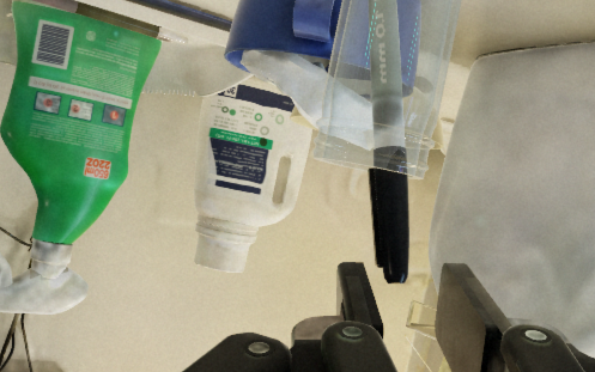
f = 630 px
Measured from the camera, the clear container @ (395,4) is 0.221 m away.
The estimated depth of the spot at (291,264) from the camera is 1.085 m.
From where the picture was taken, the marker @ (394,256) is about 0.220 m away.
